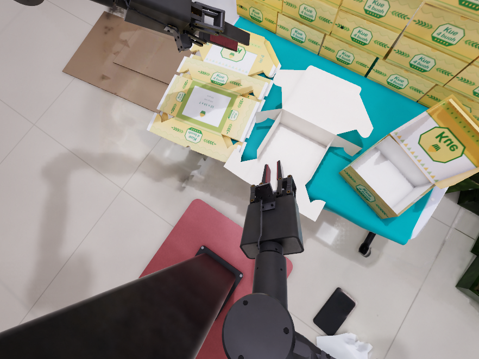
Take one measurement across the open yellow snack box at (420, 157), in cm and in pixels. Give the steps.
Real size ≈ 14.8 cm
Edges: (401, 126), (440, 188)
Size in the image = √((440 - 401)² + (188 - 126)²) = 73 px
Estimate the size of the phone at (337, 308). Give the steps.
Real size ≈ 15.8 cm
Edges: (321, 329), (348, 294)
Size in the image = √((348 - 321)² + (329 - 294)²) = 44 px
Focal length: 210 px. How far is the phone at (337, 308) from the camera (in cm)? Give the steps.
Distance = focal length · real size / size in the image = 210 · 15.8 / 44 = 75.4 cm
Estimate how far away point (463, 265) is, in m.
0.780
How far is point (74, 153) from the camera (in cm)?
100.5
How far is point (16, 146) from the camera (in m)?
1.038
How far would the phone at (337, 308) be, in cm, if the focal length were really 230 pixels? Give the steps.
Distance = focal length · real size / size in the image = 230 · 15.8 / 44 = 82.6 cm
